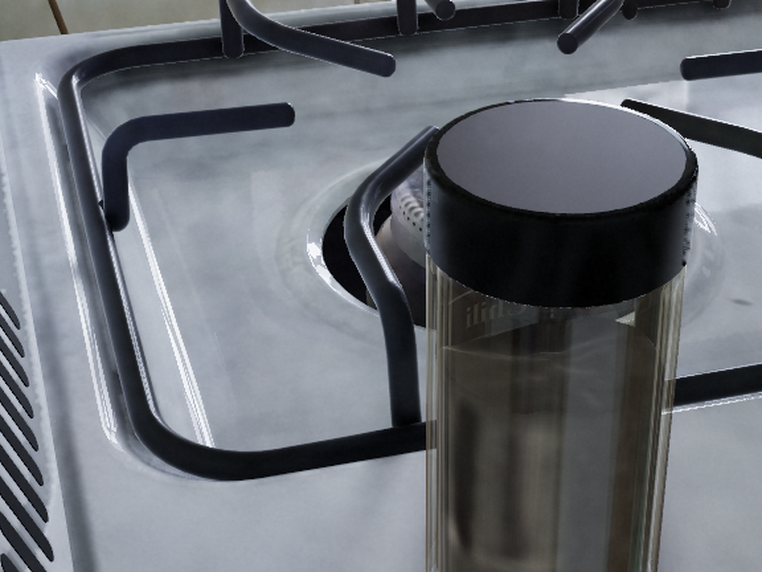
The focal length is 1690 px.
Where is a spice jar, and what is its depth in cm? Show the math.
Position in the image: (554, 293)
Edges: (426, 334), (679, 334)
Span in the image = 679 - 426 = 253 px
True span ≈ 4.2 cm
Distance from the camera = focal length × true span / span in the image = 1690 × 4.2 / 253 = 28.1 cm
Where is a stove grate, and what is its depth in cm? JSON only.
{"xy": [109, 199], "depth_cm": 44.0}
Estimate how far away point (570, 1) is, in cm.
56.8
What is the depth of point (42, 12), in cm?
174.8
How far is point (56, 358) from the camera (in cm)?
39.0
